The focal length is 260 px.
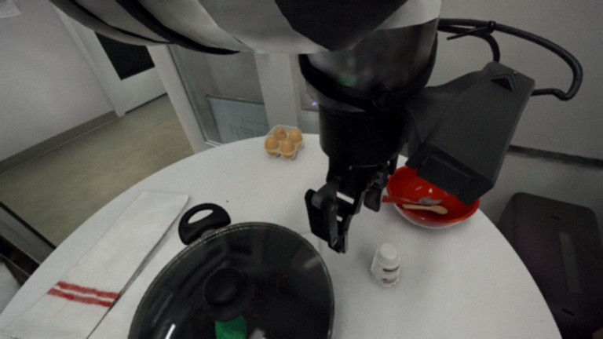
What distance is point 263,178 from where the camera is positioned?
65.9 cm

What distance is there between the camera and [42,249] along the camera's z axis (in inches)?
45.87

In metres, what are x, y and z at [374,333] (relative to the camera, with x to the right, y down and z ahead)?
(0.104, 0.235, 0.366)

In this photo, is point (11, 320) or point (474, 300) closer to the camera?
point (474, 300)

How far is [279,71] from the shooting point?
38.48 inches

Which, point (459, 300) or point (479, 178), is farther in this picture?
point (459, 300)

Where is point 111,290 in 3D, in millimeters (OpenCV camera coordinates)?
(-335, 213, 451)

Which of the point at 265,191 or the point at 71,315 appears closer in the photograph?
the point at 71,315

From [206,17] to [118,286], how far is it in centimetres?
54.2

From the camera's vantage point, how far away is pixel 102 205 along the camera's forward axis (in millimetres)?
1722

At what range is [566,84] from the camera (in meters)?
0.730

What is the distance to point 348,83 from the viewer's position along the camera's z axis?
0.510 ft

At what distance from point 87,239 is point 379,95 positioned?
687mm

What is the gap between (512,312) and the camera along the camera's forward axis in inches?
14.52

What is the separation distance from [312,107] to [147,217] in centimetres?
85.8

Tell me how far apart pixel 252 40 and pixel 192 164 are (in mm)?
722

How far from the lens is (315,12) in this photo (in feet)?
0.218
